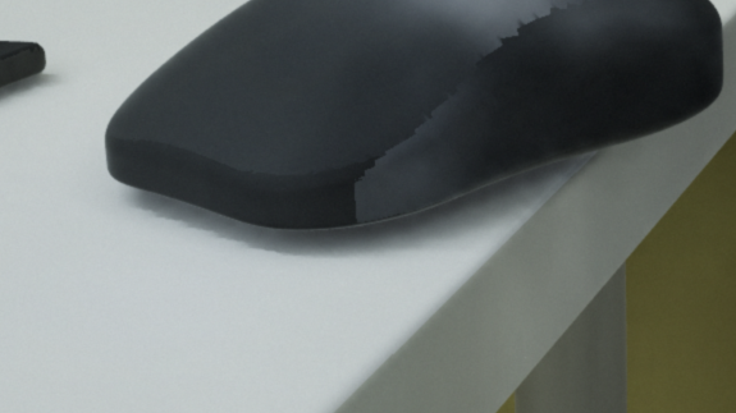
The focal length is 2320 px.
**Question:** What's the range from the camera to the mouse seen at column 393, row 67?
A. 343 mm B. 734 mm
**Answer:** A. 343 mm

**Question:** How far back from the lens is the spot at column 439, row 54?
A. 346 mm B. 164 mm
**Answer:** A. 346 mm

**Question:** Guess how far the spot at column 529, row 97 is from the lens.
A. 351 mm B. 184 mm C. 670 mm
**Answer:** A. 351 mm

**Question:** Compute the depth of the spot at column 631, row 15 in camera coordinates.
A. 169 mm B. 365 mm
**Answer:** B. 365 mm

